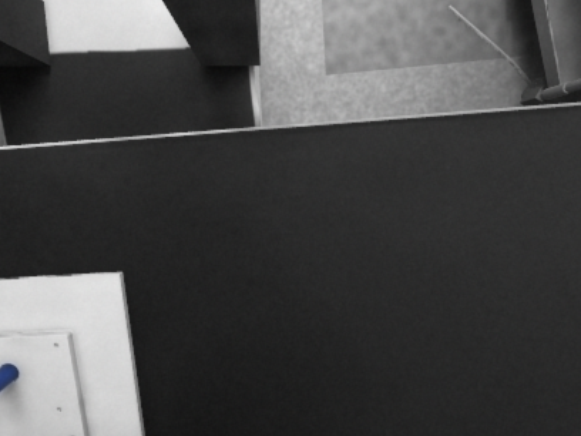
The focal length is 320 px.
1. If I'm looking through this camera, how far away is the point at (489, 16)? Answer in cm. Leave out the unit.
109.9
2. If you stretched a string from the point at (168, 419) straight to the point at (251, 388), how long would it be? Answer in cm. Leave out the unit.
8.4
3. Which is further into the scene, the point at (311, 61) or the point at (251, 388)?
point at (311, 61)
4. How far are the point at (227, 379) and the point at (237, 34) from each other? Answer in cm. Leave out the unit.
58.9
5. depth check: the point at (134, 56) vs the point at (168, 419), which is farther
point at (134, 56)
